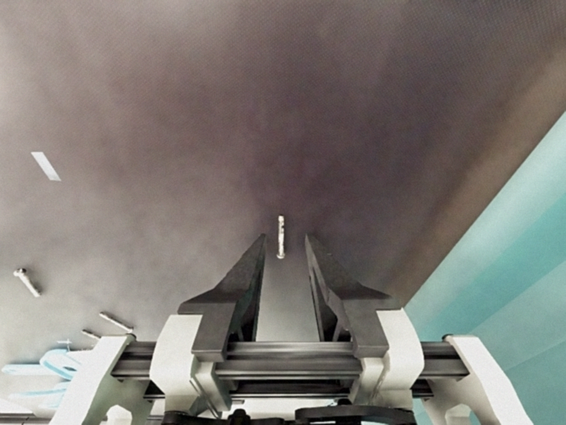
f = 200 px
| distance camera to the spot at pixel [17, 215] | 14.9 centimetres |
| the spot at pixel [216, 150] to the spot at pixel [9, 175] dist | 14.2 centimetres |
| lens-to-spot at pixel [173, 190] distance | 13.8 centimetres |
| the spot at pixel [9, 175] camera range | 13.1 centimetres |
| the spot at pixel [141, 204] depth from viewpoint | 14.5 centimetres |
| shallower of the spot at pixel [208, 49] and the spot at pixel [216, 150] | the spot at pixel [208, 49] |
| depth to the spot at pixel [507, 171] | 13.2 centimetres |
